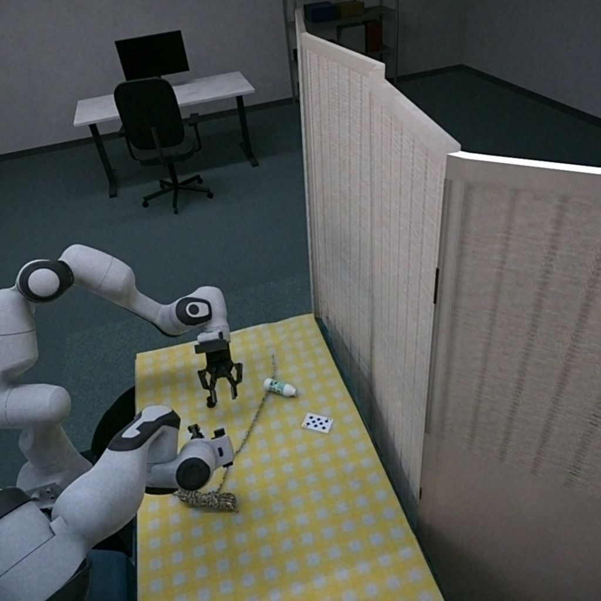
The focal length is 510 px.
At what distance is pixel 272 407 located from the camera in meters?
1.66

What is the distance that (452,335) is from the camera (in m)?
0.92

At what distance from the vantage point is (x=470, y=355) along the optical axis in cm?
92.6

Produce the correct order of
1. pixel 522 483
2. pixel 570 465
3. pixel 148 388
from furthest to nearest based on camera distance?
pixel 148 388 > pixel 522 483 > pixel 570 465

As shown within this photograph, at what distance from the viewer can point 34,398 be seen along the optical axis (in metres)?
1.25

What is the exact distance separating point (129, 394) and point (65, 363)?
80.2cm

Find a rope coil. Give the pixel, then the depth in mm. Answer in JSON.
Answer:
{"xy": [229, 499], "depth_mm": 1374}

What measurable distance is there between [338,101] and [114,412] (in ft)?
5.90

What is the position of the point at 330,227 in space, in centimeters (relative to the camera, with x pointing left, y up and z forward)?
(-10.4, 25.1, 174.3)

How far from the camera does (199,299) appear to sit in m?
1.50

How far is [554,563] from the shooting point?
1.16 metres

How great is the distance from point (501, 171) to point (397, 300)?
21.93 inches

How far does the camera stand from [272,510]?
1375 millimetres

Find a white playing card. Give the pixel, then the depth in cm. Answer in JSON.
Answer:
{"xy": [320, 426], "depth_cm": 157.4}

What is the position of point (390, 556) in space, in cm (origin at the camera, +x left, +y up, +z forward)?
(-22.2, -63.0, 124.8)

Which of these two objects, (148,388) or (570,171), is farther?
(148,388)

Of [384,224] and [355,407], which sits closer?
[384,224]

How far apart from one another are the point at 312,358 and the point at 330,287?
29.2 cm

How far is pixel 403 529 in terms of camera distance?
1.29 metres
